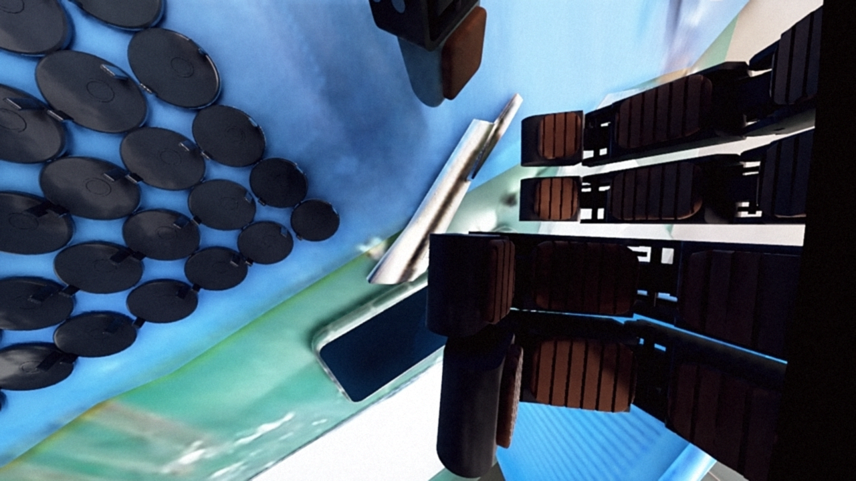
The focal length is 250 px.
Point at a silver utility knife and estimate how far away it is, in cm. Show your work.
Location: (448, 198)
Edge pixels: (389, 283), (518, 93)
Apparent span = sqrt((518 - 389)**2 + (283 - 93)**2) = 230 px
Real span ~ 13.6 cm
Distance = focal length * real span / apparent span = 250 * 13.6 / 230 = 14.8 cm
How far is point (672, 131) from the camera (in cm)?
8.0
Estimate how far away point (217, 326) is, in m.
0.13
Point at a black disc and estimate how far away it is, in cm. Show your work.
Location: (158, 147)
Edge pixels: (156, 188), (169, 128)
Apparent span = sqrt((169 - 156)**2 + (188 - 128)**2) = 61 px
Real span ~ 2.2 cm
Distance = focal length * real span / apparent span = 250 * 2.2 / 61 = 9.0 cm
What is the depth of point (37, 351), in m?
0.10
